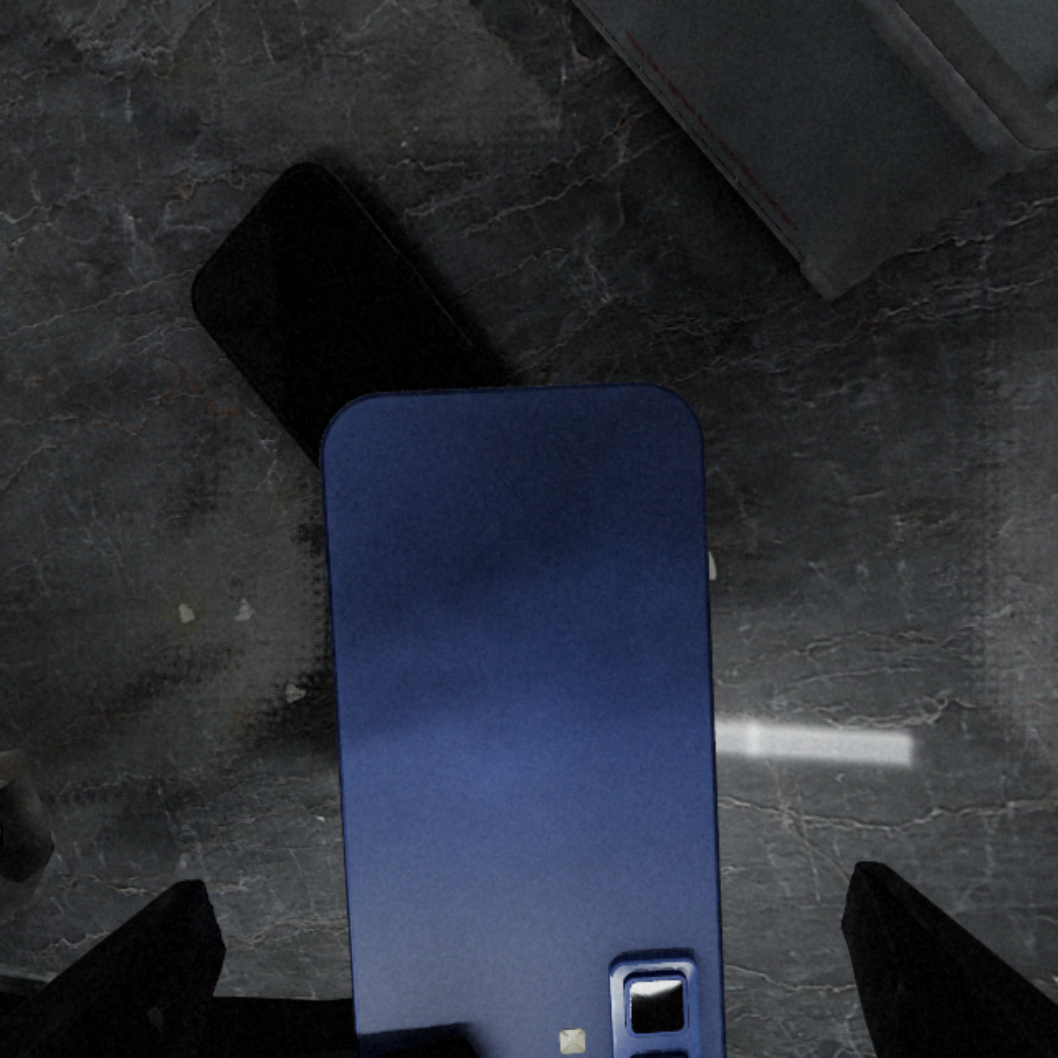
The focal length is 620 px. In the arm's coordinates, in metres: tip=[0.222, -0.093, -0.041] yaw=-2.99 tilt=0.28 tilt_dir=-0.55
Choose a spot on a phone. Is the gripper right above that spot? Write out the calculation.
Phone: at (594, 903)
Going straight down, the gripper lands at: (553, 808)
Error right in the picture ~ 0.008 m
Error up in the picture ~ -0.018 m
Picture right, in the arm's axes = (cos(yaw), sin(yaw)) = (cos(-2.99), sin(-2.99)) = (-0.989, -0.151)
Picture up, in the arm's axes = (-sin(yaw), cos(yaw)) = (0.151, -0.989)
Move = error right * picture right + error up * picture up = 0.008 * (-0.989, -0.151) + (-0.018) * (0.151, -0.989) = (-0.011, 0.017) m
Goal = tip + move = (0.222, -0.093) + (-0.011, 0.017) = (0.211, -0.076) m
Length of the move = sqrt((-0.011)**2 + 0.017**2) = 0.02025 m
Lined up (within 0.02 m)? 0.02025 >= 0.02, so no
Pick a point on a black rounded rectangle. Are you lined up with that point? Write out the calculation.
Black rounded rectangle: at (460, 339)
Going straight down, the gripper lands at: (553, 808)
Error right in the picture ~ -0.051 m
Error up in the picture ~ 0.100 m
Picture right, in the arm's axes = (cos(yaw), sin(yaw)) = (cos(-2.99), sin(-2.99)) = (-0.989, -0.151)
Picture up, in the arm's axes = (-sin(yaw), cos(yaw)) = (0.151, -0.989)
Move = error right * picture right + error up * picture up = -0.051 * (-0.989, -0.151) + 0.100 * (0.151, -0.989) = (0.066, -0.091) m
Goal = tip + move = (0.222, -0.093) + (0.066, -0.091) = (0.288, -0.184) m
Length of the move = sqrt(0.066**2 + (-0.091)**2) = 0.112 m
Lined up (within 0.02 m)? 0.112 >= 0.02, so no
